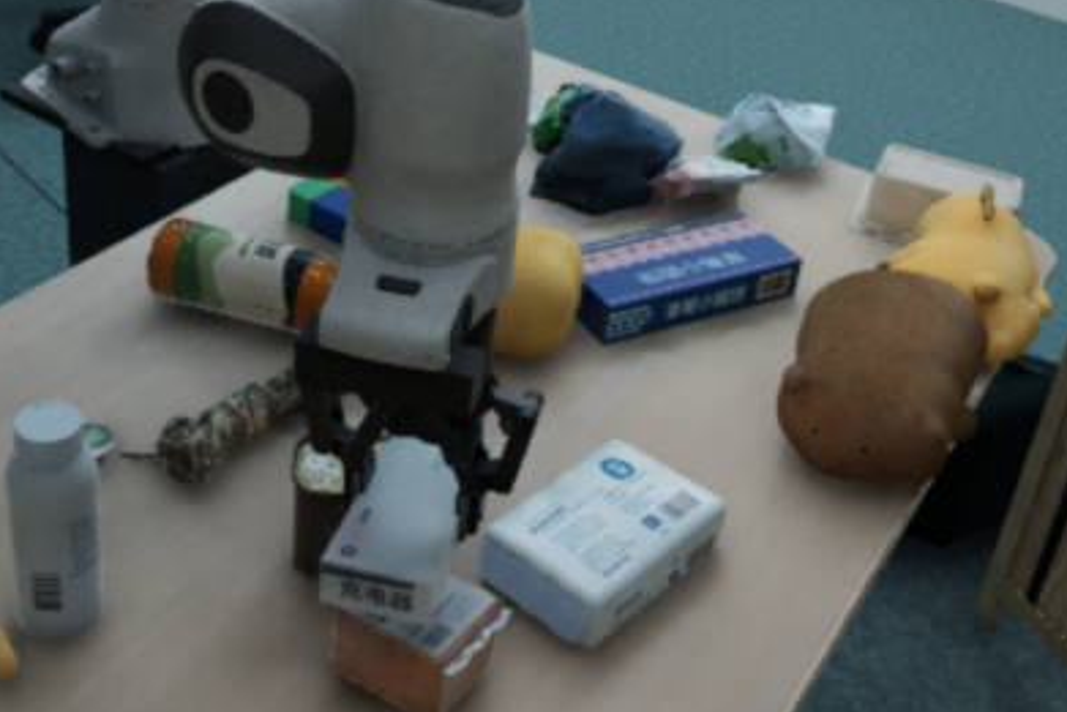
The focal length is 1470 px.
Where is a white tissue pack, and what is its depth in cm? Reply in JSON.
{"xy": [642, 514], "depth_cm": 100.7}
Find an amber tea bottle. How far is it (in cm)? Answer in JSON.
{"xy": [263, 285], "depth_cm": 116.9}
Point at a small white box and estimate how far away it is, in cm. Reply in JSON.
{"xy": [413, 549], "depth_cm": 81.4}
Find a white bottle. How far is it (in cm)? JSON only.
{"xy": [66, 609], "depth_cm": 89.2}
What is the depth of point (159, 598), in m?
0.943
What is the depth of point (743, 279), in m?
1.312
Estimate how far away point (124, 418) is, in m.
1.087
